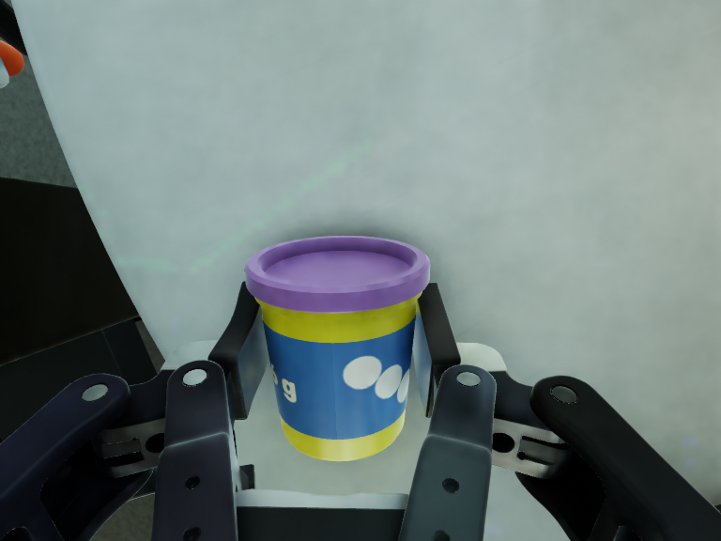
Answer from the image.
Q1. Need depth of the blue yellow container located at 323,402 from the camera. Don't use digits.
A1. One hundred twenty millimetres

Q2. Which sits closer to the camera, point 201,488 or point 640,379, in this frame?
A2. Point 201,488

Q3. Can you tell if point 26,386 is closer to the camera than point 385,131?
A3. No

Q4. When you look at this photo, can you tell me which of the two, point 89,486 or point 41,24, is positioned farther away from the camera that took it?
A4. Point 41,24

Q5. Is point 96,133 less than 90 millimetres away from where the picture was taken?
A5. No

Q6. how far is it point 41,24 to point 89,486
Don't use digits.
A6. One hundred fifty-seven millimetres

